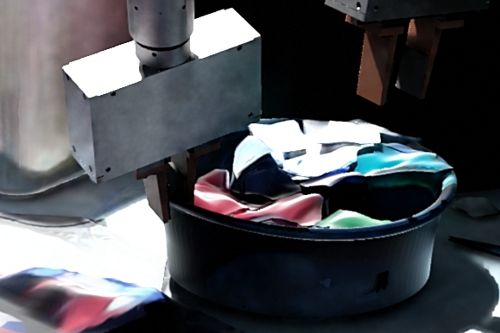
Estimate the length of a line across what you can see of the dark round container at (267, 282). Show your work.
Real size ≈ 21.7 cm
Edge pixels: (167, 262), (434, 240)
Apparent size = √((434 - 167)² + (262 - 240)²) = 268 px
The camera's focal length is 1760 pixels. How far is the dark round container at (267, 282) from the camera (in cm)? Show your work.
Depth = focal length × real size / apparent size = 1760 × 21.7 / 268 = 142.5 cm
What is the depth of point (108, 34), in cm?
164.8
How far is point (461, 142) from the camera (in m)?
1.66
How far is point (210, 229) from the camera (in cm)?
137.1
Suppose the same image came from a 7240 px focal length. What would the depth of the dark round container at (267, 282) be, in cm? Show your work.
Depth = focal length × real size / apparent size = 7240 × 21.7 / 268 = 586.2 cm
